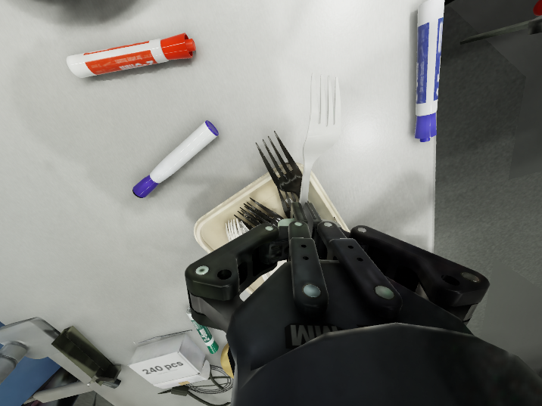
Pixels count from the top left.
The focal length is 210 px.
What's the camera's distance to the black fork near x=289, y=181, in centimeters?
About 20.5 cm
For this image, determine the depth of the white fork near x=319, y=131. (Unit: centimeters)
About 13.4 cm
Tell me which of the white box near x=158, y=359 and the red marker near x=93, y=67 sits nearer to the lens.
The red marker
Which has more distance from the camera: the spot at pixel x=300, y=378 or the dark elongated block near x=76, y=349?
The dark elongated block near x=76, y=349
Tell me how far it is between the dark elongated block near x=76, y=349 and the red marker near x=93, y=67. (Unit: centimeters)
About 50.7 cm
